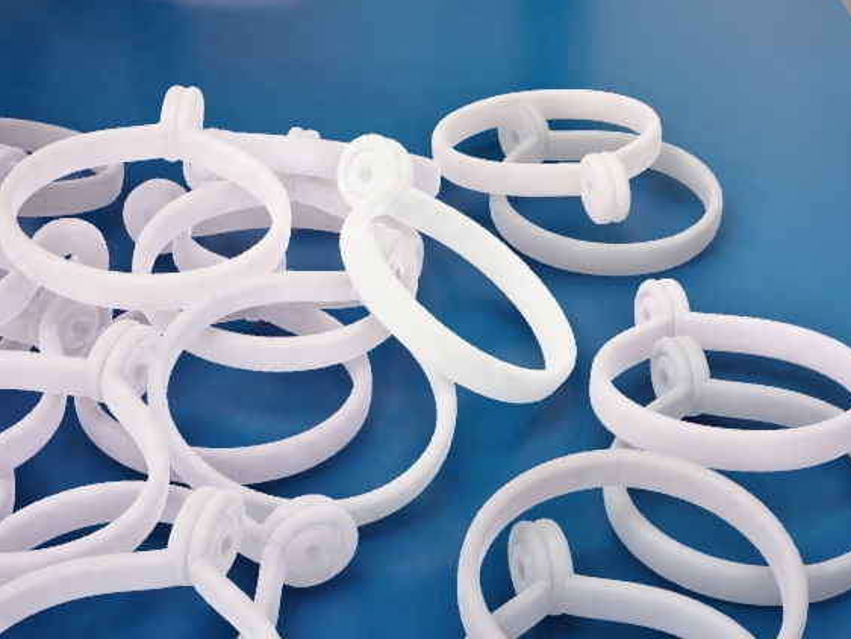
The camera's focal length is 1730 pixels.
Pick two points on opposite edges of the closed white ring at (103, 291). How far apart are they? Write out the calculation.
Real span ~ 4.3 cm
Edges: (23, 272), (260, 161)
Apparent span = sqrt((260 - 23)**2 + (272 - 161)**2) = 262 px
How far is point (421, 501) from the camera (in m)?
0.25
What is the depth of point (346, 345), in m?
0.27
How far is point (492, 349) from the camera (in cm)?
29.0
